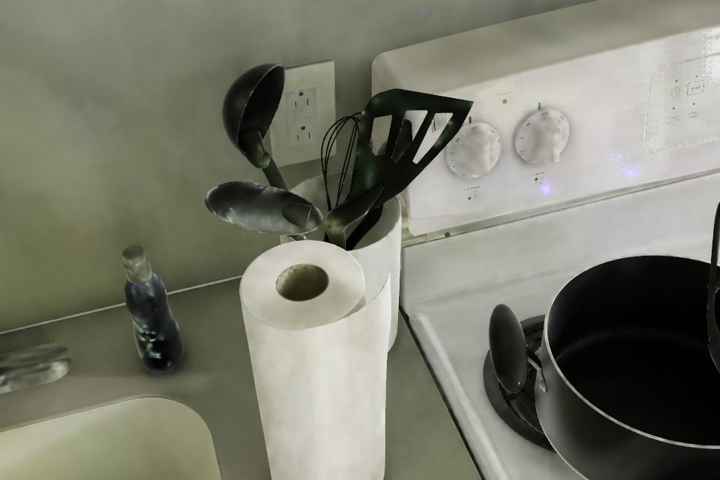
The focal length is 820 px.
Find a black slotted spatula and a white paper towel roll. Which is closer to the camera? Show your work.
Black slotted spatula: pixel (385, 180), depth ≈ 77.3 cm
White paper towel roll: pixel (302, 310), depth ≈ 58.1 cm
Compare the depths: 58.1 < 77.3
Answer: white paper towel roll
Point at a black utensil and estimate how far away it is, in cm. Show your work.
Location: (295, 216)
Endpoints: (258, 232), (269, 186)
Span in pixels = √((269 - 258)² + (232 - 186)²) = 47 px
Real span ≈ 4.1 cm
Distance = focal length · real span / span in pixels = 820 · 4.1 / 47 = 71.5 cm
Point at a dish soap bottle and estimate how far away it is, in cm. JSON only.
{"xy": [146, 293], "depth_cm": 83.6}
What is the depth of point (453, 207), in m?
0.850
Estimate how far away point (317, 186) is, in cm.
85.6
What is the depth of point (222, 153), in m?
0.882
